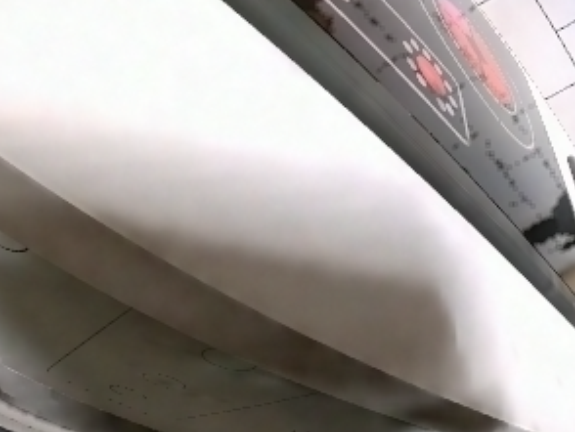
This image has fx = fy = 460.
Query: From where the camera is, is the surface at column 439, row 106 the more distant one compared to the surface at column 210, row 237?
Result: Yes.
Query: Ranking the surface at column 214, row 145 and the surface at column 441, row 69 by distance from the camera, which comes out farther?
Result: surface at column 441, row 69
Query: From the viewpoint of this shot, is the surface at column 544, row 40 under 60 cm away?
Result: Yes.
Query: If I drew a straight line from the surface at column 263, row 290 to the surface at column 439, row 106, how long would it be? [centimeters]
Result: 6.8
Query: What's the distance between the surface at column 214, row 145 and the surface at column 210, row 237? [centimeters]
Result: 1.1
